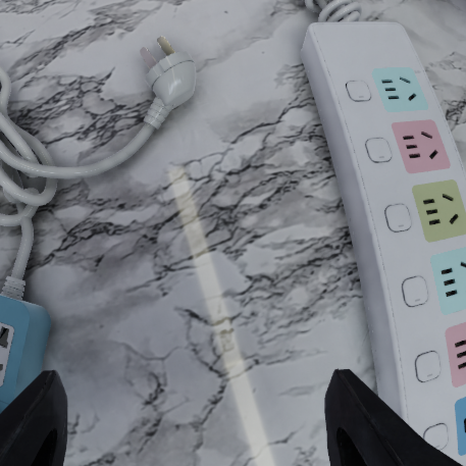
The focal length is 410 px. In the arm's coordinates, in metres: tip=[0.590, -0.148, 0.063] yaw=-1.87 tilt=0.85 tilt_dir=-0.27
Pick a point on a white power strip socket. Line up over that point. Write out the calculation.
White power strip socket: at (368, 66)
Where the gripper would land: (203, 362)
Gap right in the picture ≈ 0.111 m
Gap up in the picture ≈ 0.175 m
Picture right, in the arm's axes = (cos(yaw), sin(yaw)) = (cos(-1.87), sin(-1.87)) = (-0.295, -0.956)
Picture up, in the arm's axes = (-sin(yaw), cos(yaw)) = (0.956, -0.295)
Move = gap right × picture right + gap up × picture up = 0.111 × (-0.295, -0.956) + 0.175 × (0.956, -0.295) = (0.135, -0.158) m
Goal = tip + move = (0.590, -0.148) + (0.135, -0.158) = (0.725, -0.306) m
Distance to move = √(0.135² + (-0.158)²) = 0.208 m
Already lined up (within 0.02 m)? 0.208 ≥ 0.02, so no
